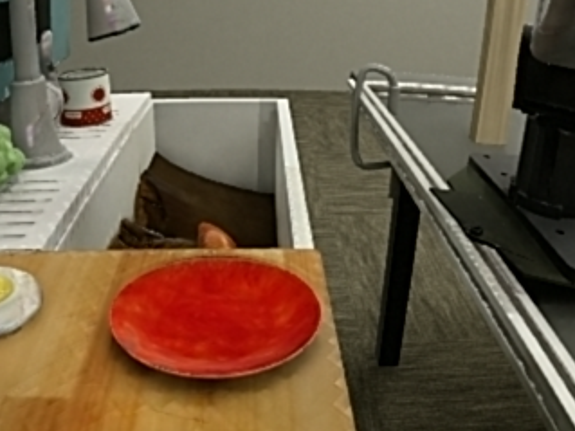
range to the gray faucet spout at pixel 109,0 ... 0.414 metres
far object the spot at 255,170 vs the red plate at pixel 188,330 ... the spot at 255,170
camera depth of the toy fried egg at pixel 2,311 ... 0.270 metres
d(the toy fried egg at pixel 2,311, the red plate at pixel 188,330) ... 0.095 metres
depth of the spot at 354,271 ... 1.440 metres
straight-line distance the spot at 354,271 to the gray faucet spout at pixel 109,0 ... 1.107 metres
